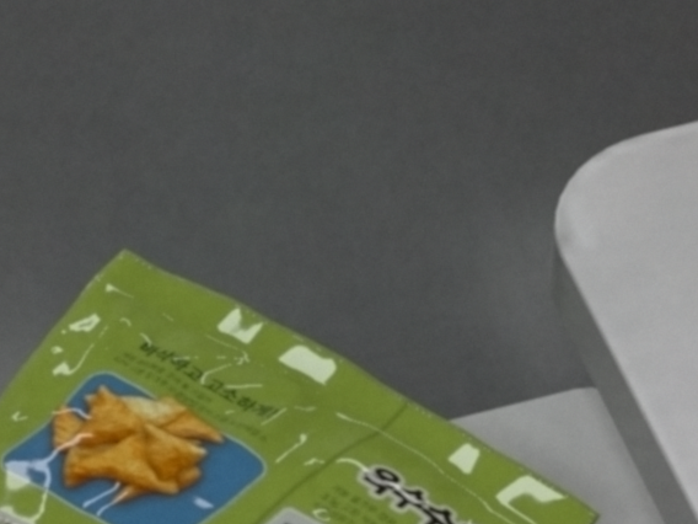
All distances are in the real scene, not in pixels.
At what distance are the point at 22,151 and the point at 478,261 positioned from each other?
39.0cm

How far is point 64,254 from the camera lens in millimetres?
1799

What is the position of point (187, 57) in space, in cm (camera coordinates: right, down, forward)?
(-13.4, -16.9, 195.8)

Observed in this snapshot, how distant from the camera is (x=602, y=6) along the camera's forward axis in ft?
6.442

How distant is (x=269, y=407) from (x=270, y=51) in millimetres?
1326

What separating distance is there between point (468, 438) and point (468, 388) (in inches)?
40.45

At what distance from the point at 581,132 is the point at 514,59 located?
0.105m

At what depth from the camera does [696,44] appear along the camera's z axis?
191.9 centimetres

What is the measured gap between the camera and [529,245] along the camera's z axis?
5.798 ft

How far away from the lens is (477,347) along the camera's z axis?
1696 millimetres

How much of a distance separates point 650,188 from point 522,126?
3.855ft

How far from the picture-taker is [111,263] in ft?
2.286

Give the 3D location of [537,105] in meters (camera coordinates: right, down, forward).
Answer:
(0.149, -0.124, 1.881)

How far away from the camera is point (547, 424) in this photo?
0.688 metres

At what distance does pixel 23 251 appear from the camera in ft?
5.919

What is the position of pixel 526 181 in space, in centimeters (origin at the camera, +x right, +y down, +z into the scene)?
(13.6, -6.2, 181.8)

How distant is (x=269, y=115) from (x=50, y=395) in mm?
1249

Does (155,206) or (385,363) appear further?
(155,206)

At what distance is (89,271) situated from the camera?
178.3cm
